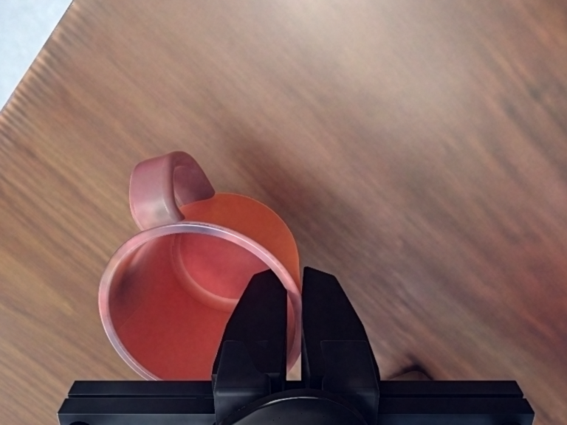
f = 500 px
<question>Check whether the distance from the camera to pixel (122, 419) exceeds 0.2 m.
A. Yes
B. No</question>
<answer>B.</answer>
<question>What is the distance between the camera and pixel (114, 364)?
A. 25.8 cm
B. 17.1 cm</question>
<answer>A.</answer>
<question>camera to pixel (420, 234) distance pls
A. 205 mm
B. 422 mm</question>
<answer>A.</answer>
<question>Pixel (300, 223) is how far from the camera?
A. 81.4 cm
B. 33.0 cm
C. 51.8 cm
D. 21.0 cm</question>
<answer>D.</answer>
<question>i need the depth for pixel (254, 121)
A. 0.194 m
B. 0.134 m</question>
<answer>A.</answer>
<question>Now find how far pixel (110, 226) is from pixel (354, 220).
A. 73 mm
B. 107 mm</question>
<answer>B.</answer>
